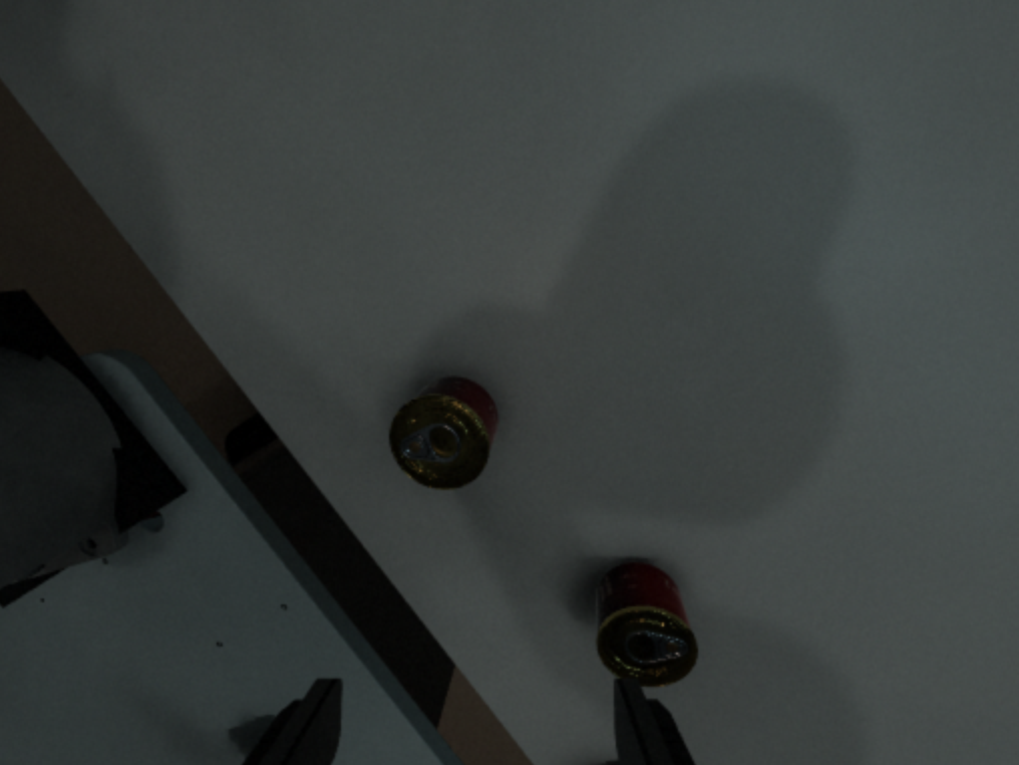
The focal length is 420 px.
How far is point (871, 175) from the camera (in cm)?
19.0
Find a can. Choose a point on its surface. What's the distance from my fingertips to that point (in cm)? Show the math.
Where the fingertips would meet: at (479, 692), depth ~ 13.6 cm
Can: at (644, 603), depth ~ 22.4 cm
Ahead = object depth - fingertip depth = 22.4 - 13.6 = 8.8 cm
Right of the fingertips ~ 8.2 cm
Down from the fingertips ~ 2.5 cm
Distance = sqrt(ahead**2 + right**2 + down**2) = sqrt(8.8**2 + 8.2**2 + 2.5**2) = 12.3 cm
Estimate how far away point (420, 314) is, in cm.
23.7
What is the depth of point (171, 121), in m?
0.23
